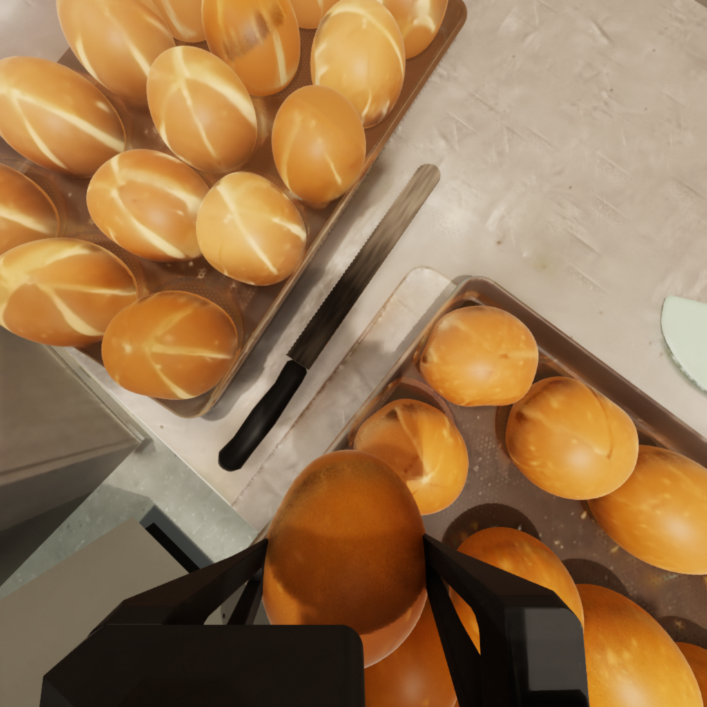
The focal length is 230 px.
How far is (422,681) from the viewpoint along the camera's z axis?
16.6cm

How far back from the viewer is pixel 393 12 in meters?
0.245

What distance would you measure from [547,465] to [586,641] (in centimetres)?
14.4

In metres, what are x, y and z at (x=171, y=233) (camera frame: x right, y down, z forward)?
(-0.173, -0.114, 0.218)

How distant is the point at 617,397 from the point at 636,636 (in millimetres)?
193

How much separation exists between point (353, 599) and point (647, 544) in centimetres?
26.0

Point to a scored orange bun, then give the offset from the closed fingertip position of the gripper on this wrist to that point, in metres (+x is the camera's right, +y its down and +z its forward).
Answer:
(565,436), offset (0.176, -0.043, 0.055)

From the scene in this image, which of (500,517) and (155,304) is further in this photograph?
(500,517)

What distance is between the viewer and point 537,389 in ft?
0.709

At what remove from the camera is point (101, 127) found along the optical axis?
0.244m

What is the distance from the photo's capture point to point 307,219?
0.269 m

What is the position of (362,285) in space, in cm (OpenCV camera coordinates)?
(1.0, -7.6, 25.5)

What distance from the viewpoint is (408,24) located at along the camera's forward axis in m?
0.250

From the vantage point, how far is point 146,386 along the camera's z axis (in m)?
0.194

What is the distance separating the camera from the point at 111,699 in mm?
48

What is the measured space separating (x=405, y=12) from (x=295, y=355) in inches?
15.03

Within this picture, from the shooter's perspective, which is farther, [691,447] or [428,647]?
[691,447]
